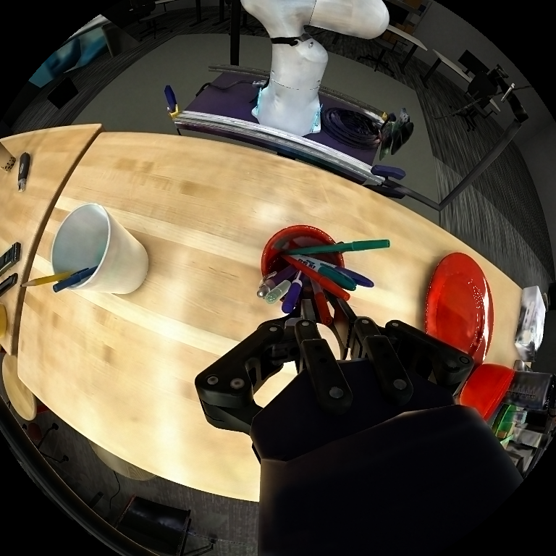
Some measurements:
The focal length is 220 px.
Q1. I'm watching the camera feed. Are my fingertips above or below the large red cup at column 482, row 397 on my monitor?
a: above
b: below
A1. a

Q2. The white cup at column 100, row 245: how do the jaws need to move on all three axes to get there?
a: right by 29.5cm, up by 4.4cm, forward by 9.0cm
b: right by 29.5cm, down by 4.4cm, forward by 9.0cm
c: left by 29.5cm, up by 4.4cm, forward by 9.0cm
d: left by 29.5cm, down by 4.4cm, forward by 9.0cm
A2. c

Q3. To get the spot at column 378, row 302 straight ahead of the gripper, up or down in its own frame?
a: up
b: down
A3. b

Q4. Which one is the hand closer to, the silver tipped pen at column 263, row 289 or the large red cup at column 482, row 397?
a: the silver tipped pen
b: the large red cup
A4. a

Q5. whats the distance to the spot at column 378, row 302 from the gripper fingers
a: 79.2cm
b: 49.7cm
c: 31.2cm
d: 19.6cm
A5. d

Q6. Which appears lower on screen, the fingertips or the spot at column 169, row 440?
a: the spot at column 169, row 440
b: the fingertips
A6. a

